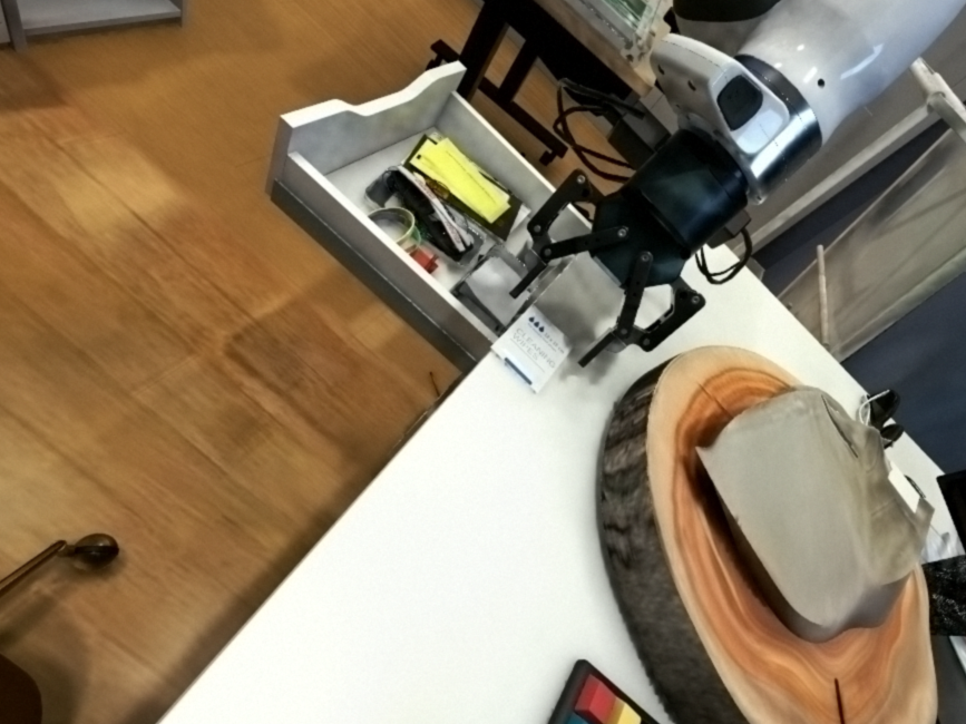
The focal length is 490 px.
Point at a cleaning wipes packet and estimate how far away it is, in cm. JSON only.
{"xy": [546, 346], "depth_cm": 43.6}
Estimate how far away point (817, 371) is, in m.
0.717
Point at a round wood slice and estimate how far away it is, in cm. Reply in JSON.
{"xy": [675, 574], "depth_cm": 32.0}
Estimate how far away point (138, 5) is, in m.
1.252
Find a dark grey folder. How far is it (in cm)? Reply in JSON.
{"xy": [504, 222], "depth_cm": 70.5}
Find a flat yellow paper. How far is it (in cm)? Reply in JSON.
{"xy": [491, 211], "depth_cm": 69.3}
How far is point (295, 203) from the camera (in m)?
0.523
